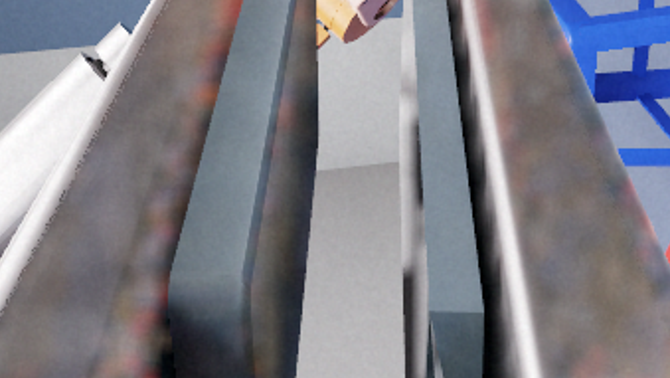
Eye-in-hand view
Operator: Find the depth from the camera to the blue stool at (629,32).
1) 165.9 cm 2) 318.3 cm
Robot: 1
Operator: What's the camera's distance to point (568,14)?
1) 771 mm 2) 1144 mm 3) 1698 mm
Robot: 3
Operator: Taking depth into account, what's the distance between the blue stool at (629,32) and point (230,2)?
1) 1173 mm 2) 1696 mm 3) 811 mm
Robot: 2
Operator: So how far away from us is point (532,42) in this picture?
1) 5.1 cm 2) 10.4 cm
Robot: 1
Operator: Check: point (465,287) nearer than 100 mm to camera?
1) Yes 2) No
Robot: 1
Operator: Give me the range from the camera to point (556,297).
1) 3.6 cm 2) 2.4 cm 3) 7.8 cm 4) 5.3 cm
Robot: 1
